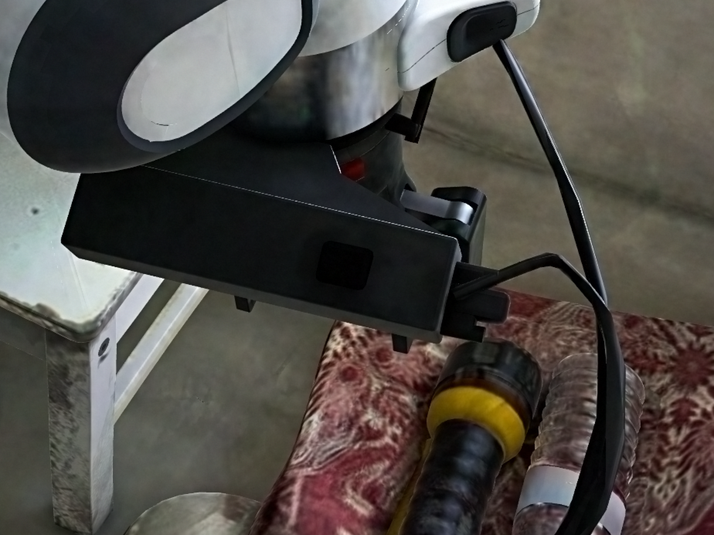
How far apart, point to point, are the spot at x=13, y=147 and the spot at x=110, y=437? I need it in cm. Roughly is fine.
Roughly 19 cm.

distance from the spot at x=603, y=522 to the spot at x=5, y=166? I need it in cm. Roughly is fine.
Roughly 40 cm.

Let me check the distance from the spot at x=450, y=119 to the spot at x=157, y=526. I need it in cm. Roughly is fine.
Roughly 35 cm.

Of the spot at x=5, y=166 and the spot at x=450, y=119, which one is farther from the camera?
The spot at x=450, y=119.

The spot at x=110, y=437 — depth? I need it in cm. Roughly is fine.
Roughly 98 cm.

